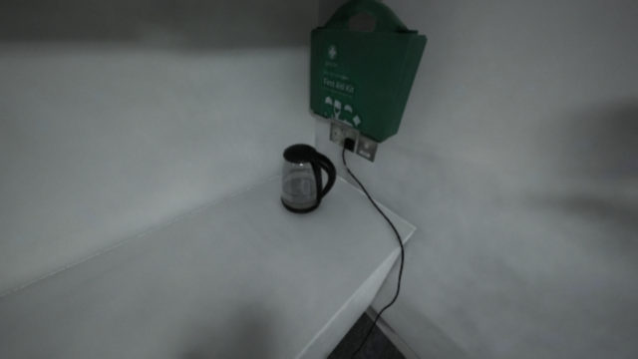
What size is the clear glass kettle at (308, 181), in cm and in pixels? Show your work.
Actual size ~ 22.9 cm
Opposite edges: (308, 144), (308, 207)
Size in pixels = 207 - 144 = 63 px
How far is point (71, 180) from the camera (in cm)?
45.1
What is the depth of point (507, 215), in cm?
46.1
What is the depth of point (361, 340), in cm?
112.6
